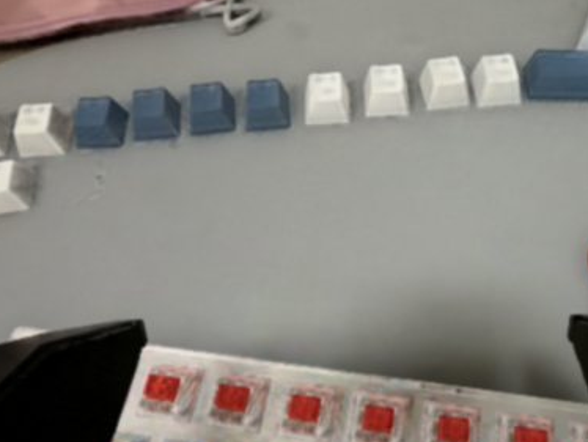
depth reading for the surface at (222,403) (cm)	14.0
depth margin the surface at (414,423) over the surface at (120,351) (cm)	3.7
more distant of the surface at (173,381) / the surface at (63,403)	surface at (173,381)
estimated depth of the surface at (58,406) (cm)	7.9
